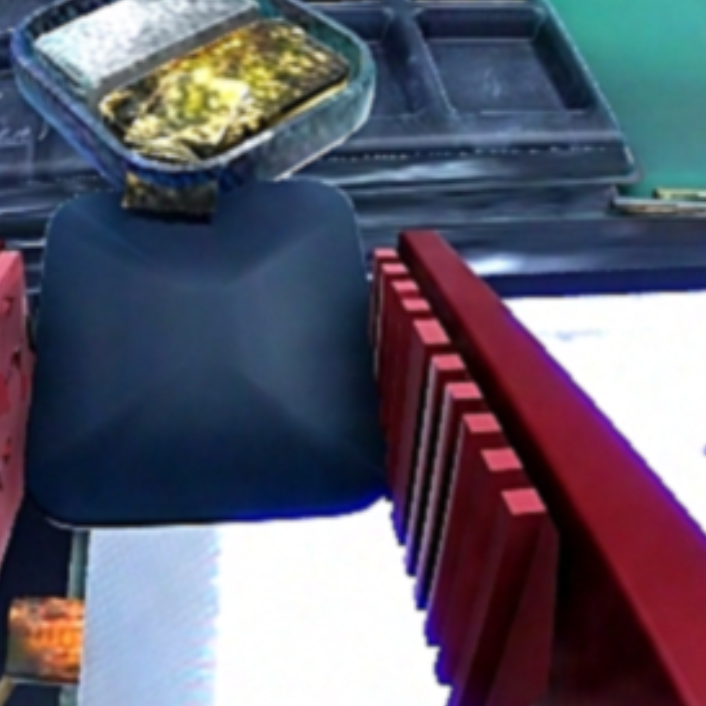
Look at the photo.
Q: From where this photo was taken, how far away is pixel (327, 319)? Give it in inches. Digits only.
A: 3.2
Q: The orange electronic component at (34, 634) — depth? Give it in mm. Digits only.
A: 263
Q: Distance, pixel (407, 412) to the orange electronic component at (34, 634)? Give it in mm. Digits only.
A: 253
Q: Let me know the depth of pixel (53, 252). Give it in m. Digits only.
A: 0.081
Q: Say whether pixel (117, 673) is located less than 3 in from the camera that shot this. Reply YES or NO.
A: NO
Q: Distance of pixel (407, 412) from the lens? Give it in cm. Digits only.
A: 6.5
